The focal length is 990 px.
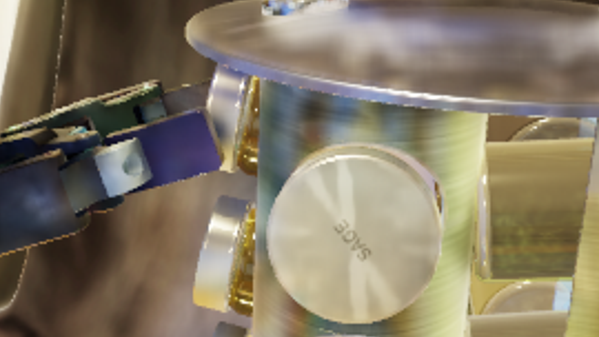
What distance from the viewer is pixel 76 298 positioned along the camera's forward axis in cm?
74.7

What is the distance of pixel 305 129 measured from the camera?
0.889 feet

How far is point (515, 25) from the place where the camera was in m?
0.289

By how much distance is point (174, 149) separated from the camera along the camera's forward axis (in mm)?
341

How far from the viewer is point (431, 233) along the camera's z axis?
24.8 cm

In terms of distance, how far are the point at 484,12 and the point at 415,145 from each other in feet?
0.200

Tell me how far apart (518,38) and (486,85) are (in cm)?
3.8

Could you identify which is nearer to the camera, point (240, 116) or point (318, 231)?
point (318, 231)

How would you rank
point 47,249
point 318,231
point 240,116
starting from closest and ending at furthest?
point 318,231 → point 240,116 → point 47,249

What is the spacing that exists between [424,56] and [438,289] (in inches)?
2.75

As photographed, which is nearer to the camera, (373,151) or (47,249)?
(373,151)

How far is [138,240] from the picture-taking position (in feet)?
2.363

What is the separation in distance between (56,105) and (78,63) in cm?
3.9

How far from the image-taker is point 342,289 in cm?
25.3

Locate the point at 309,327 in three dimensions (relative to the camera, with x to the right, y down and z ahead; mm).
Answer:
(3, 46, 286)

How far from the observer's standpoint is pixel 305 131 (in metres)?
0.271

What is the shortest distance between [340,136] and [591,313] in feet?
0.290

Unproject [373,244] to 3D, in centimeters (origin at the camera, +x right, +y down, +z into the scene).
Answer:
(1.9, 1.9, 25.0)

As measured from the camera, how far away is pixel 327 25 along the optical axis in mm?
290

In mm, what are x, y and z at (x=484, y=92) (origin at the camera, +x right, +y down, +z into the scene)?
(45, -18, 240)

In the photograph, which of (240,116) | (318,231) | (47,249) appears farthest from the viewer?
(47,249)
